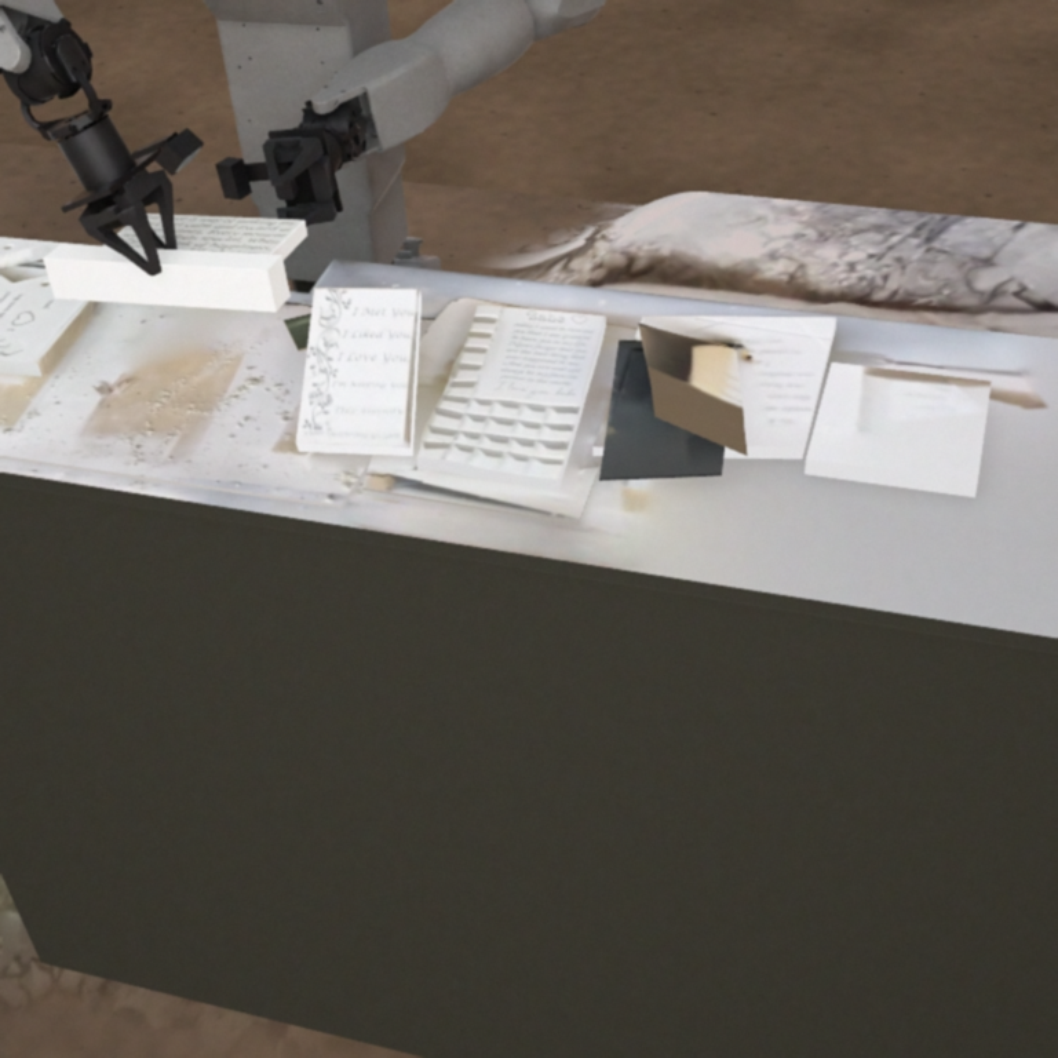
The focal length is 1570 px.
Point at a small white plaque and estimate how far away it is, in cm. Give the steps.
Location: (371, 358)
Opposite edges: (305, 367), (417, 373)
Span in the image = √((417 − 305)² + (373 − 367)²) = 112 px
Physical span ≈ 11.9 cm
Distance from the camera = focal length × physical span ÷ span in the image = 1570 × 11.9 ÷ 112 = 166.8 cm
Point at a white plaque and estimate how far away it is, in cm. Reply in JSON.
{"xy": [248, 261], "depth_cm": 156.2}
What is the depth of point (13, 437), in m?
1.679
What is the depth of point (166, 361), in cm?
177.2
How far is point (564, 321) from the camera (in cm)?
173.8
